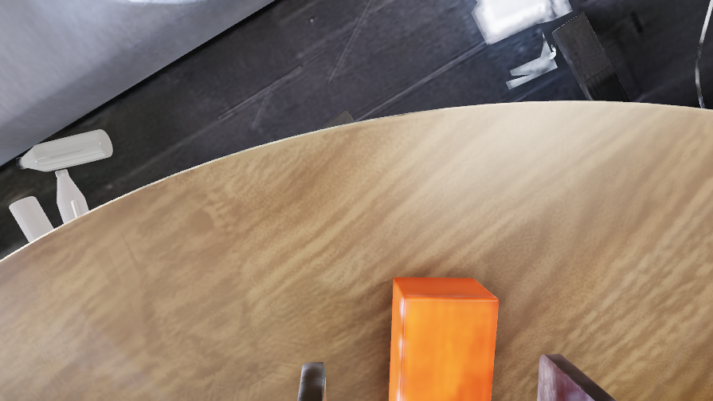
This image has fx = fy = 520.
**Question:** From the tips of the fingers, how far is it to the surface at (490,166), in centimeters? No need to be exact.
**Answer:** 7 cm

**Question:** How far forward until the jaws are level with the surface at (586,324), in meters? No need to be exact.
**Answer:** 0.02 m

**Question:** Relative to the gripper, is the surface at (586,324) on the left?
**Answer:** Nope

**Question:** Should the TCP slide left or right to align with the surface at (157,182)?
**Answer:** Left

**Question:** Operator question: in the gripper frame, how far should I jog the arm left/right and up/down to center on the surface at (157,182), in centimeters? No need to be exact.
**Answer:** Left 9 cm and up 6 cm

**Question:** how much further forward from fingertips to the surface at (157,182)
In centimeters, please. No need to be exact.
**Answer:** 2 cm

